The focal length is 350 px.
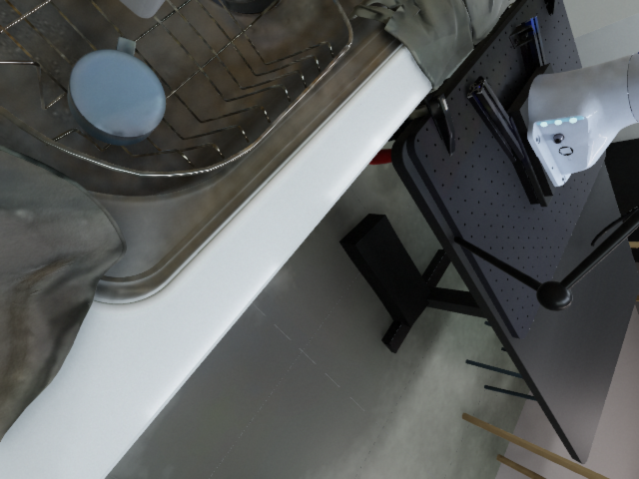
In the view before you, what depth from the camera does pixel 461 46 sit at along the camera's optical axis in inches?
16.46

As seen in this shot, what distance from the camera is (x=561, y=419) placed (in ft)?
2.967

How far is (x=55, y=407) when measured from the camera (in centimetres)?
20.4

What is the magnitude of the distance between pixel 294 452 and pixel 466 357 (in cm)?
109.4

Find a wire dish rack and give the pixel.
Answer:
[35,133]

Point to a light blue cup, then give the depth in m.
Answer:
(100, 90), 0.295 m

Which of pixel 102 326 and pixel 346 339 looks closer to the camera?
pixel 102 326

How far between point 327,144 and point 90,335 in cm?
22.6

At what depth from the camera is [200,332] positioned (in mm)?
251

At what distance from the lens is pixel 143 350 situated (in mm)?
230

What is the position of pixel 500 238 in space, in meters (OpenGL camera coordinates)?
(0.357, 0.003, -0.698)

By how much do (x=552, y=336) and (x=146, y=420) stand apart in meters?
0.943

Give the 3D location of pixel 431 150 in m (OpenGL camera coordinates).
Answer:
(0.182, 0.145, -0.574)

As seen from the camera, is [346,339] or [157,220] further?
[346,339]

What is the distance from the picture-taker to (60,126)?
35.8 centimetres

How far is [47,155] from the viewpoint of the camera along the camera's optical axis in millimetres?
350

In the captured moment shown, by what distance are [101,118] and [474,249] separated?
0.526m

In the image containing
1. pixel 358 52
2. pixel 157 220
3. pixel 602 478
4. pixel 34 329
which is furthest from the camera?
pixel 602 478

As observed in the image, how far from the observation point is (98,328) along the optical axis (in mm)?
216
